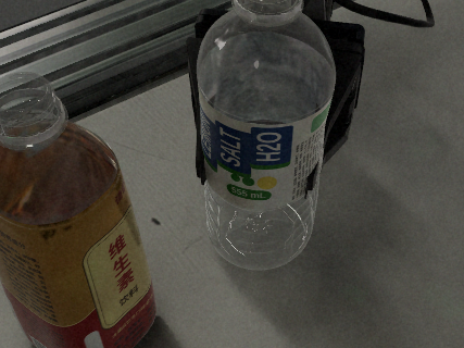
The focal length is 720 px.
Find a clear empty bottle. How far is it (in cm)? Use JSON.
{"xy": [248, 52], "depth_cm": 32.7}
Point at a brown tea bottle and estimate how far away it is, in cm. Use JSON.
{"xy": [82, 273], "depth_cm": 33.5}
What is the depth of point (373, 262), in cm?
46.8
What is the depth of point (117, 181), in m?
0.33
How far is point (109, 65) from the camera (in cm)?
56.3
